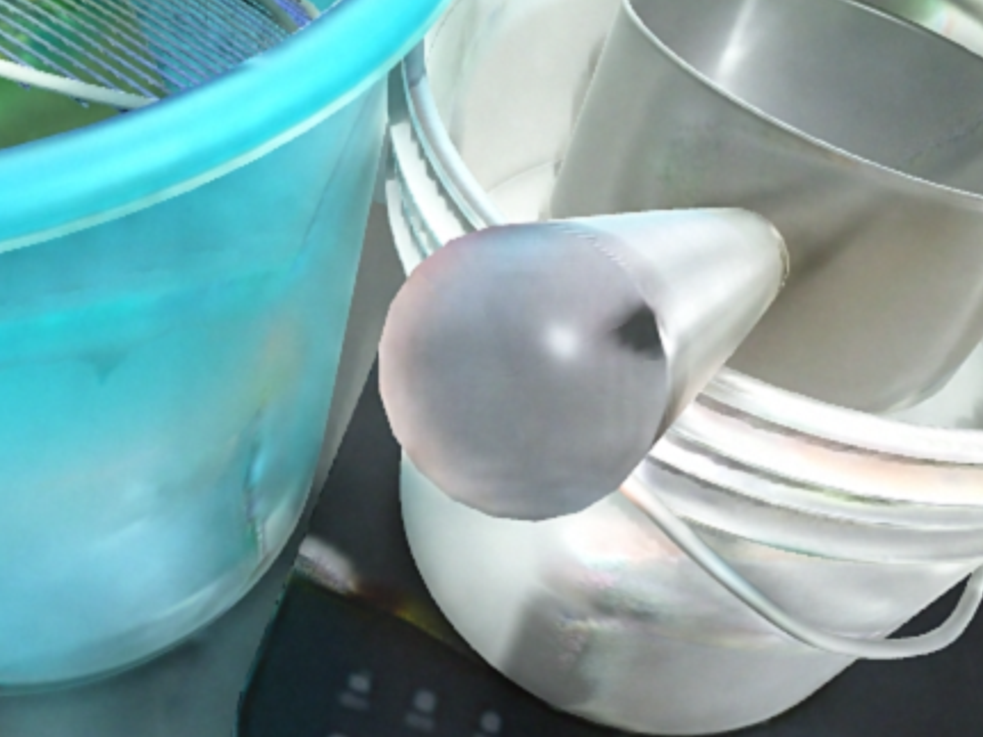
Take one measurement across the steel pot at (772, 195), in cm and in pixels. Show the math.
True size ~ 13.1 cm
Edges: (561, 164), (905, 410)
Apparent size = sqrt((905 - 561)**2 + (410 - 164)**2) = 423 px
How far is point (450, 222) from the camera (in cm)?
25.7
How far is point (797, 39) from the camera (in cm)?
39.5
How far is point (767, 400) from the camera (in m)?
0.216
